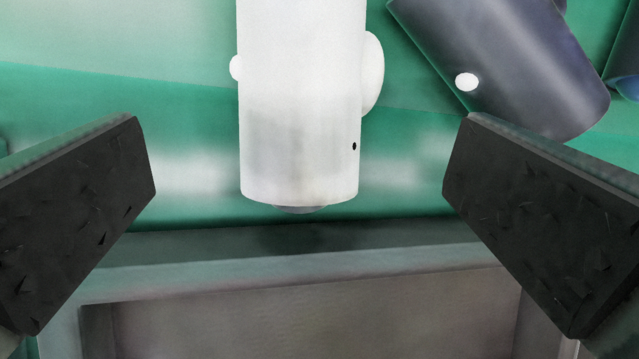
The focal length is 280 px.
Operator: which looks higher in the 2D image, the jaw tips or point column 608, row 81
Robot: Point column 608, row 81
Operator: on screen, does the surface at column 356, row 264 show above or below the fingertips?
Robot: Below
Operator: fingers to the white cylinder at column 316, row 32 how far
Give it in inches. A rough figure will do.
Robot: 2 inches
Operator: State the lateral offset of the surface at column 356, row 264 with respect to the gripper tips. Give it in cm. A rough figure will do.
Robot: Right: 3 centimetres
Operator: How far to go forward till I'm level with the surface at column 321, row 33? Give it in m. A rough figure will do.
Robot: 0.03 metres
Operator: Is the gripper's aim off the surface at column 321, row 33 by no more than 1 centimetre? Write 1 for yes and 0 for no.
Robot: 0
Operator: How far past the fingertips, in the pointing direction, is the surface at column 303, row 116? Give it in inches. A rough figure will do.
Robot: 1 inch
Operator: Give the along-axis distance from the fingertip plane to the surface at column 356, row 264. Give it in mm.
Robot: 24 millimetres
